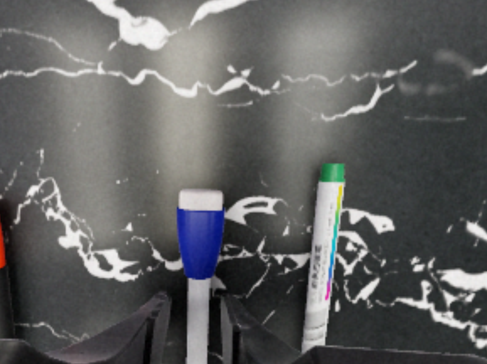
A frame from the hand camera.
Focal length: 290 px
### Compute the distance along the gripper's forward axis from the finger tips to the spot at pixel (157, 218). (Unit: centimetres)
Estimated 2.3 centimeters.

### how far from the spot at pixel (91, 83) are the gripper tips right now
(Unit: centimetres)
About 10.6 centimeters from the spot at pixel (91, 83).

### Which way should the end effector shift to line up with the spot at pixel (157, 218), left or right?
The spot at pixel (157, 218)? left.

